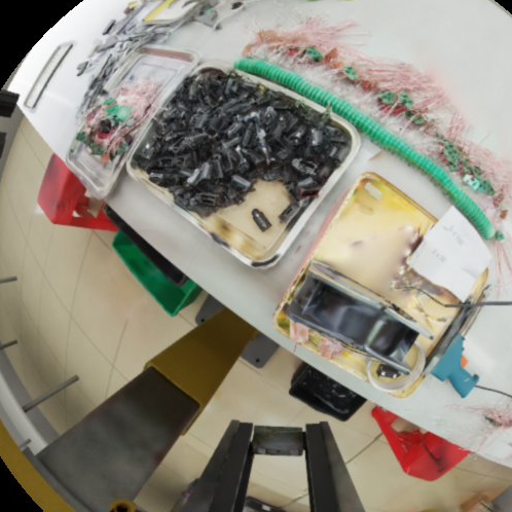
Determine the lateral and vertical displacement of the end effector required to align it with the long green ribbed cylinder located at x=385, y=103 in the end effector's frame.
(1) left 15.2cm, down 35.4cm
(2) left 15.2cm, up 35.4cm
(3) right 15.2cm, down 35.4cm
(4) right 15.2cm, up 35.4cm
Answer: (4)
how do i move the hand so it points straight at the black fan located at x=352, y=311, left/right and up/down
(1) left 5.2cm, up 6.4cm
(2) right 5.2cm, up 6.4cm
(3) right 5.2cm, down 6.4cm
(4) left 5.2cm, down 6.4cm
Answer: (2)
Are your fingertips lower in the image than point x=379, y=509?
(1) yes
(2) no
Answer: (2)
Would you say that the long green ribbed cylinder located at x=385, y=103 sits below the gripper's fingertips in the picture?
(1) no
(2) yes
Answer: (1)
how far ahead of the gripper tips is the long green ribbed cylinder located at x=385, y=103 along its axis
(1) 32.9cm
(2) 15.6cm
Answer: (2)
